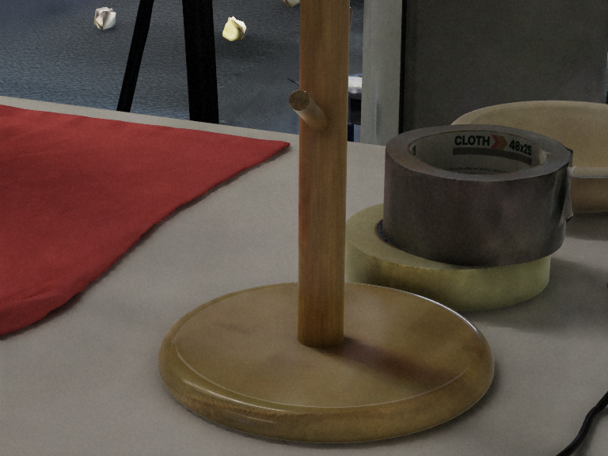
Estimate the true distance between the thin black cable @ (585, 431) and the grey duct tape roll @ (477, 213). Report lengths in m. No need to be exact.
0.16

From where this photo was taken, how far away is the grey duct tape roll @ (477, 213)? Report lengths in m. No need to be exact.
0.84

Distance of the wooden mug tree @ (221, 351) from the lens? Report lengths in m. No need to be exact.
0.77

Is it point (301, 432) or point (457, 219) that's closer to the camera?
point (301, 432)

